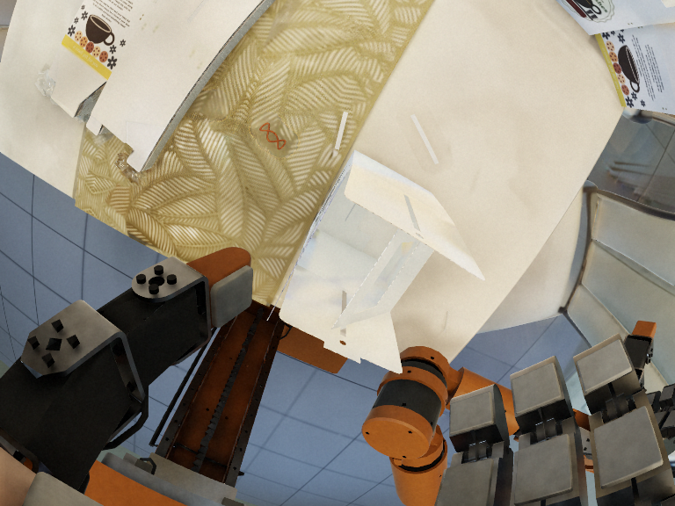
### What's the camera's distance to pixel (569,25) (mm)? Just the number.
272

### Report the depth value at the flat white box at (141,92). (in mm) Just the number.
309

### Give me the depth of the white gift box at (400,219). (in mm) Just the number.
198

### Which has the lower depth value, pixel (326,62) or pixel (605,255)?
pixel (326,62)

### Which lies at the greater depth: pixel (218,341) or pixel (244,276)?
pixel (218,341)

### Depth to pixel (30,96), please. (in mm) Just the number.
338

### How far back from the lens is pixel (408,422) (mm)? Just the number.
265

